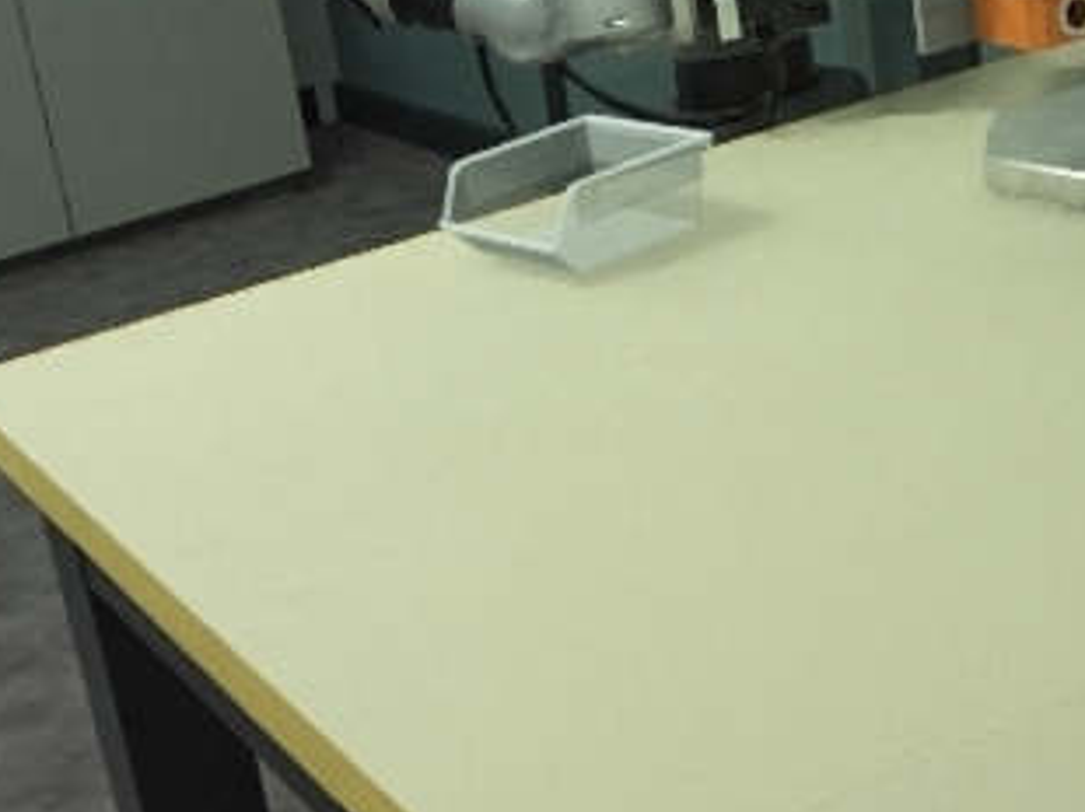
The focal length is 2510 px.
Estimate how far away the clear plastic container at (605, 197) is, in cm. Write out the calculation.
Real size ≈ 12.2 cm
Endpoints: (448, 175), (702, 211)
Size in the image = √((702 − 448)² + (211 − 175)²) = 257 px
Distance = focal length × real size ÷ size in the image = 2510 × 12.2 ÷ 257 = 119.2 cm
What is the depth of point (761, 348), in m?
1.020
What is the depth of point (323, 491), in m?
0.955
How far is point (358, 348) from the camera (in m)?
1.107
